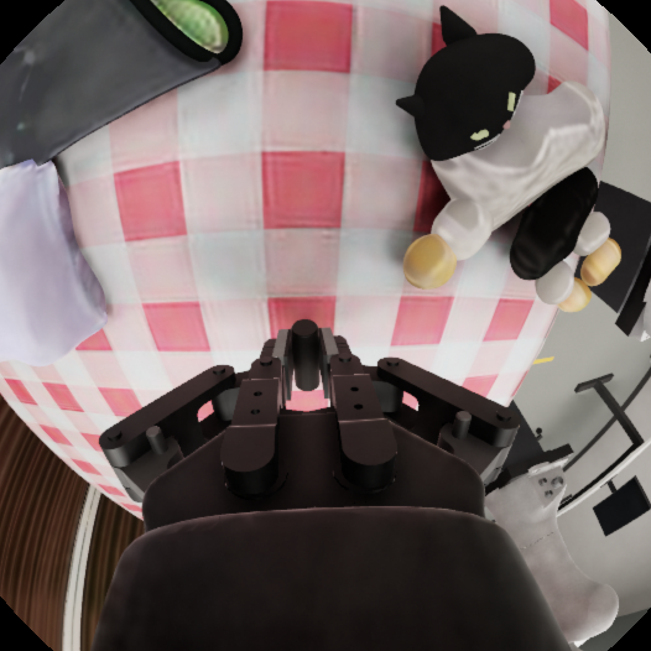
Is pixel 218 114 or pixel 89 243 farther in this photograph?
pixel 89 243

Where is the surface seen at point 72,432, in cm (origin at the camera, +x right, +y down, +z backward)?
(-29.8, 12.4, -23.5)

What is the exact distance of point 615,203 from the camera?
202 millimetres

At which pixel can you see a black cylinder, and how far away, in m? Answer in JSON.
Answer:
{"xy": [303, 337], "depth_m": 0.139}

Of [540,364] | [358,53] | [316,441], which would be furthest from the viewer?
[540,364]

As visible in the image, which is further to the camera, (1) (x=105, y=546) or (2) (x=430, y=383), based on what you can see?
(1) (x=105, y=546)

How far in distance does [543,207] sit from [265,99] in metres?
0.153

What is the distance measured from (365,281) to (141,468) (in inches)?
5.71

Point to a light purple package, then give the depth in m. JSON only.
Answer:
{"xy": [17, 224], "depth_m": 0.084}

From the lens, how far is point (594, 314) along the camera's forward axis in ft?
3.864

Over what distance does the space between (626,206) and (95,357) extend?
55.3cm

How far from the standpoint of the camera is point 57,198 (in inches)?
3.95

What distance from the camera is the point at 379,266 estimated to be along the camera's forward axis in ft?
0.538

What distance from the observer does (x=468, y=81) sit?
0.069 m

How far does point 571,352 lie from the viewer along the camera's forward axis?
133.6 centimetres

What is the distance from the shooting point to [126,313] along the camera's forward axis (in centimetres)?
16.1

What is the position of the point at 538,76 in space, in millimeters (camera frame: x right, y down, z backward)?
(124, -148, -93)

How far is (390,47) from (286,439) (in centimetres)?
16.9

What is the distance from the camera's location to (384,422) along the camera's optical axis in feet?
0.216
